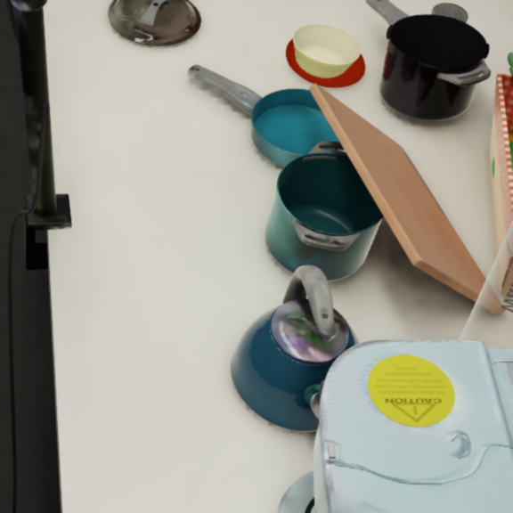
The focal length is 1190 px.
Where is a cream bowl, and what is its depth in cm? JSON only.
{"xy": [321, 60], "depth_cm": 145.0}
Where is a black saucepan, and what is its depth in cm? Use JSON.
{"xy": [428, 56], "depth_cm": 144.3}
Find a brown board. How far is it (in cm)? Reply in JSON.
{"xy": [425, 241], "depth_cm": 113.9}
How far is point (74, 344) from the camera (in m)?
1.133
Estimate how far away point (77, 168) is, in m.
1.292
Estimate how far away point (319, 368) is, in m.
1.055
